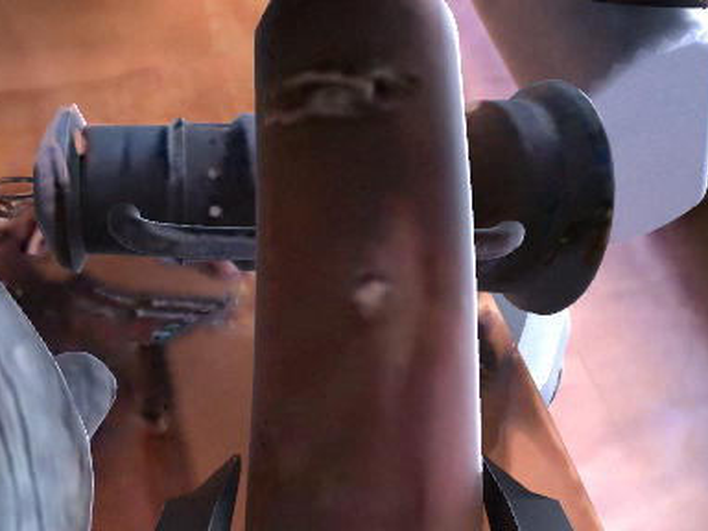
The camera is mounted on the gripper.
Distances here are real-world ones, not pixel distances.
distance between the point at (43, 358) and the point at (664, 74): 17 inches
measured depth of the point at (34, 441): 10 inches
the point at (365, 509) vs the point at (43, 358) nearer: the point at (365, 509)
